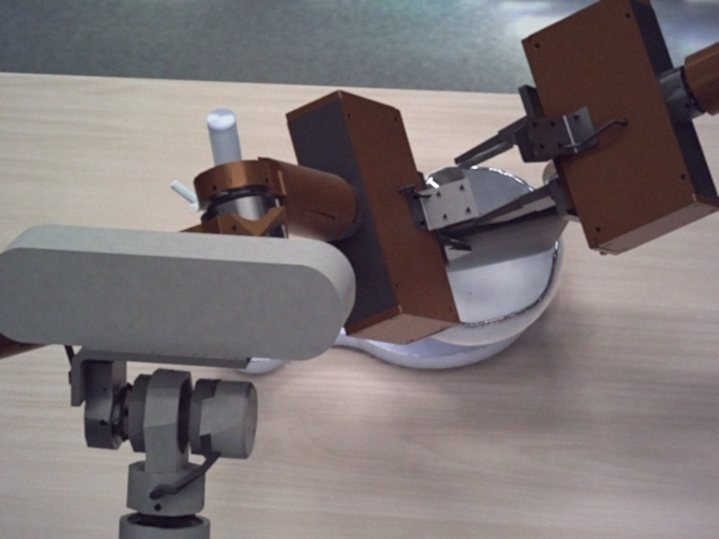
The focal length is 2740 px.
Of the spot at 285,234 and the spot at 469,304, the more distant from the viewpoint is the spot at 469,304.
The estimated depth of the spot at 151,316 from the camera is 1.16 m.
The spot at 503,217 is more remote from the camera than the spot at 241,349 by 0.72 m.
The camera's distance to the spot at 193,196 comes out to 1.94 m.
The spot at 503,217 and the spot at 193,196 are 0.23 m apart.
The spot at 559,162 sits 1.84 m from the camera.
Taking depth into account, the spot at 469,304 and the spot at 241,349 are 0.89 m apart.
